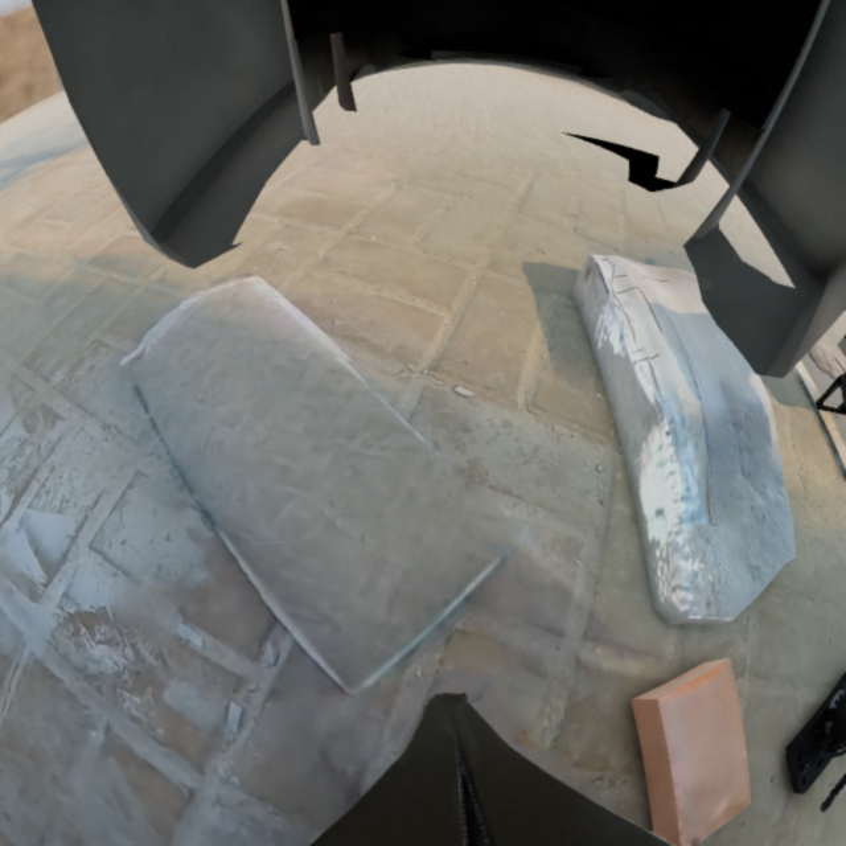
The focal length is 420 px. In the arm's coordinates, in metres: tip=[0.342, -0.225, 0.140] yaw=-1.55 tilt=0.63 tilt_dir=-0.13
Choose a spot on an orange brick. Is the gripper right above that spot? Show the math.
Orange brick: pixel (695, 793)
Spot straight below the gripper: (398, 683)
Offset right in the image ≈ 0.216 m
Offset up in the image ≈ -0.123 m
Image right, in the arm's axes = (cos(yaw), sin(yaw)) = (cos(-1.55), sin(-1.55)) = (0.021, -1.000)
Image up, in the arm's axes = (-sin(yaw), cos(yaw)) = (1.000, 0.021)
Move = offset right × image right + offset up × image up = 0.216 × (0.021, -1.000) + (-0.123) × (1.000, 0.021) = (-0.118, -0.219) m
Goal = tip + move = (0.342, -0.225) + (-0.118, -0.219) = (0.224, -0.444) m
Distance to move = √((-0.118)² + (-0.219)²) = 0.249 m
Lined up (within 0.02 m)? 0.249 ≥ 0.02, so no
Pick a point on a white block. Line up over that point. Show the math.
White block: pixel (723, 505)
Spot straight below the gripper: (398, 683)
Offset right in the image ≈ 0.307 m
Offset up in the image ≈ 0.125 m
Image right, in the arm's axes = (cos(yaw), sin(yaw)) = (cos(-1.55), sin(-1.55)) = (0.021, -1.000)
Image up, in the arm's axes = (-sin(yaw), cos(yaw)) = (1.000, 0.021)
Move = offset right × image right + offset up × image up = 0.307 × (0.021, -1.000) + 0.125 × (1.000, 0.021) = (0.131, -0.304) m
Goal = tip + move = (0.342, -0.225) + (0.131, -0.304) = (0.473, -0.529) m
Distance to move = √(0.131² + (-0.304)²) = 0.331 m
Lined up before the move (within 0.02 m)? 0.331 ≥ 0.02, so no
